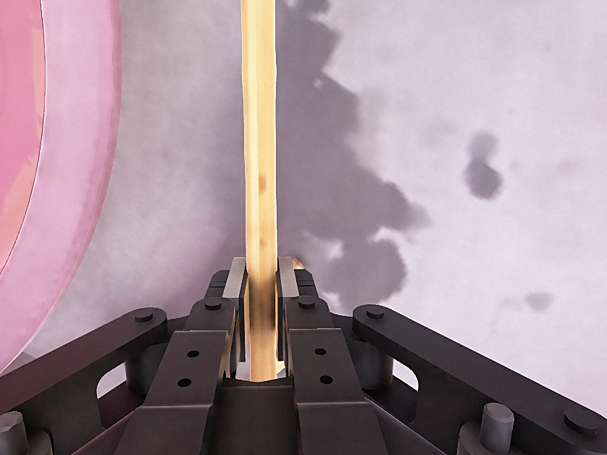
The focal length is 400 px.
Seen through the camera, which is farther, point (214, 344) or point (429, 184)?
point (429, 184)

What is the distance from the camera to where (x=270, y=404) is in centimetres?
7.9

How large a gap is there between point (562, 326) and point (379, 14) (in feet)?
1.04

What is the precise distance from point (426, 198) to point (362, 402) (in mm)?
293

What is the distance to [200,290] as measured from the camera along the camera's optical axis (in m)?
0.35

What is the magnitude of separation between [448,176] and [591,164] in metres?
0.12

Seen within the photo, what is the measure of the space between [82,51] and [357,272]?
266 millimetres

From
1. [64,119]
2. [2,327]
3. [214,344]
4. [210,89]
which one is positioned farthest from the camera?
[210,89]

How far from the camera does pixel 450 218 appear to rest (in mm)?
351

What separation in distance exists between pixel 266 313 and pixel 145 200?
0.23 meters

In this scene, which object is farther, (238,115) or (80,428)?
(238,115)

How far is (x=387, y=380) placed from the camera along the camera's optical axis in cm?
11.3

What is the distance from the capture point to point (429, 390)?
94mm

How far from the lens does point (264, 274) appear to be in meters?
0.14

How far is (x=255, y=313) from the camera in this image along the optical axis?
0.465 ft

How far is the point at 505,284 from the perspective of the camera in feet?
1.22

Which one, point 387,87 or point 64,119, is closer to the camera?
point 64,119

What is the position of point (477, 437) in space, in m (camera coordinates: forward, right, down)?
(0.082, 0.033, 0.040)

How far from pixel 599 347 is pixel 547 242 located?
120 mm

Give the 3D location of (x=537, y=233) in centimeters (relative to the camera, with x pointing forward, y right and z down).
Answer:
(36.1, 19.9, 0.5)

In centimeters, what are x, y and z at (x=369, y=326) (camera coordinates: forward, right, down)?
(10.6, 1.7, 2.5)

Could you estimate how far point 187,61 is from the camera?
0.980ft

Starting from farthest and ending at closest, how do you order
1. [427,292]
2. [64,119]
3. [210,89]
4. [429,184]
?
[427,292] > [429,184] > [210,89] > [64,119]
